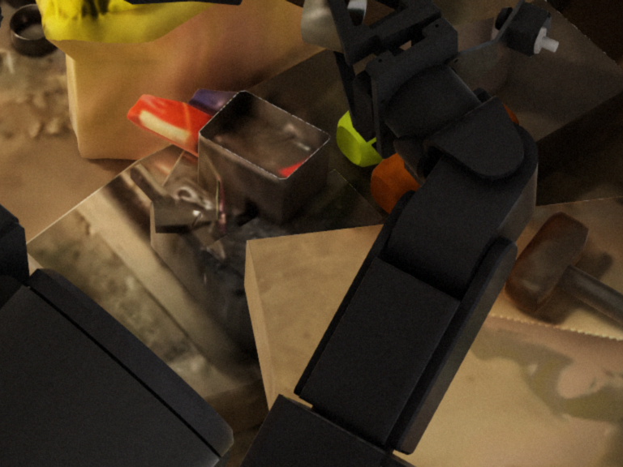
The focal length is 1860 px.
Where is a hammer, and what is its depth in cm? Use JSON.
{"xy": [559, 270], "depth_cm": 159.8}
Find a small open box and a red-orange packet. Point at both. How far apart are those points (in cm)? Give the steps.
Small open box: pixel (271, 173), depth: about 190.3 cm
Red-orange packet: pixel (183, 132), depth: about 198.3 cm
Offset across the image: about 10.6 cm
Depth offset = 198.3 - 190.3 = 8.0 cm
Distance = sqrt(offset across the image^2 + depth offset^2) = sqrt(10.6^2 + 8.0^2) = 13.3 cm
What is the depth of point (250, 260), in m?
1.637
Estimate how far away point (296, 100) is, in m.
2.076
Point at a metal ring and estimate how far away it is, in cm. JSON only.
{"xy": [40, 44], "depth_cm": 230.8}
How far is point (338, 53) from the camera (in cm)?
129.1
